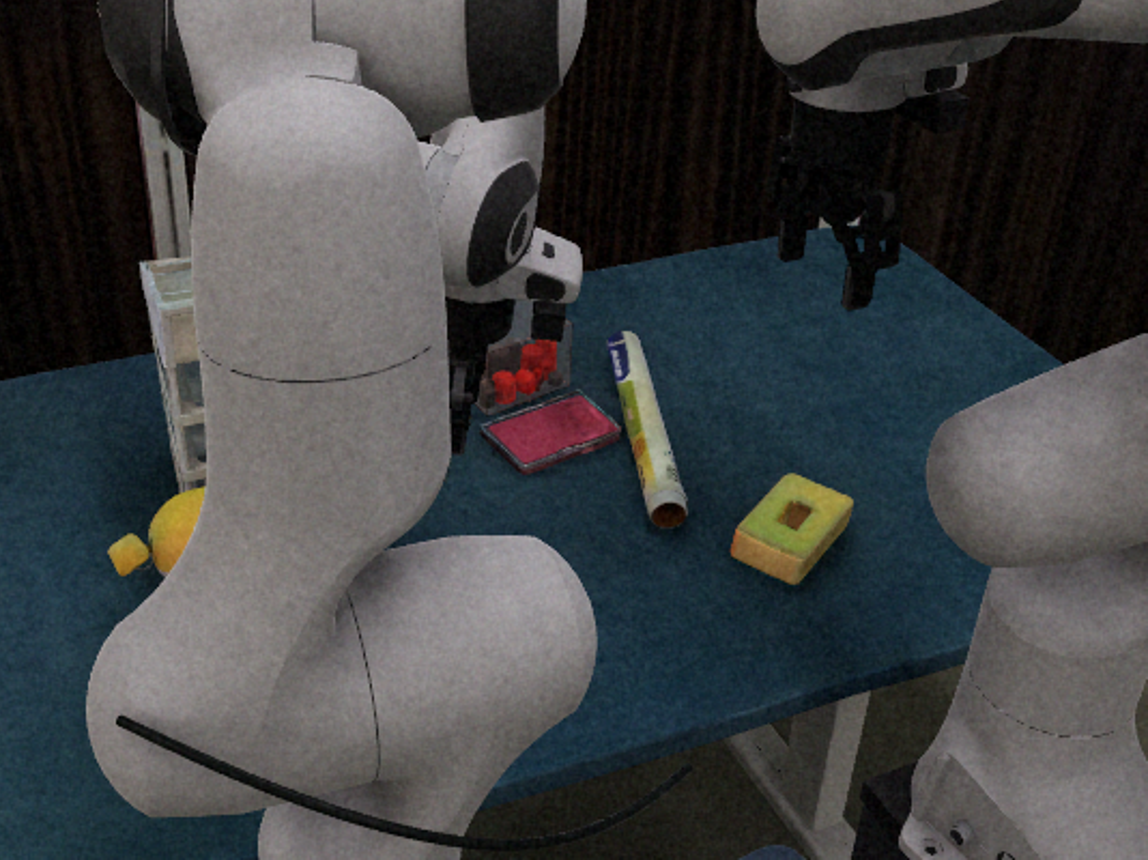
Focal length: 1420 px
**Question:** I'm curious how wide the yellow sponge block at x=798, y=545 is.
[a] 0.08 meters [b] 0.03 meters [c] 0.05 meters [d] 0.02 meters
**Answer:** [a]

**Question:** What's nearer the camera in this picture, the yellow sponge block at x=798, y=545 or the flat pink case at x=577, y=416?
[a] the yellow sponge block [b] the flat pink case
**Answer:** [a]

